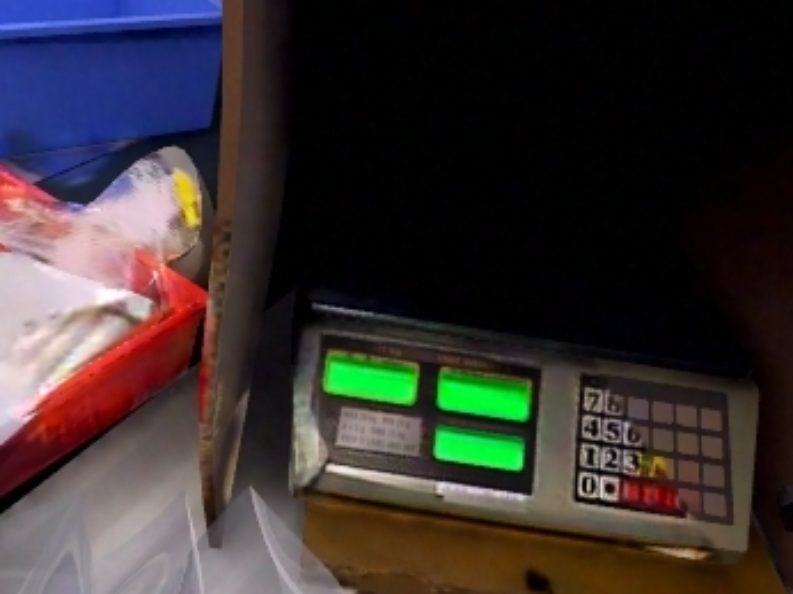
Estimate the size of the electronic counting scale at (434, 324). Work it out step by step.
Physical span ≈ 34.3 cm
Edges: (291, 328), (758, 398)
Span in the image = sqrt((758 - 291)^2 + (398 - 328)^2) = 472 px
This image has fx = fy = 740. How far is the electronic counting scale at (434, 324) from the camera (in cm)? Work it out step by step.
Distance = focal length * physical span / span in the image = 740 * 34.3 / 472 = 53.8 cm
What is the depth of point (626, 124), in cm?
71.8
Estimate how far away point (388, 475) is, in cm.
50.2
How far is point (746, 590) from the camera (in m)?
0.509
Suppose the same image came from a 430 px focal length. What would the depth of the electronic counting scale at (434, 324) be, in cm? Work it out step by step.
Distance = focal length * physical span / span in the image = 430 * 34.3 / 472 = 31.2 cm
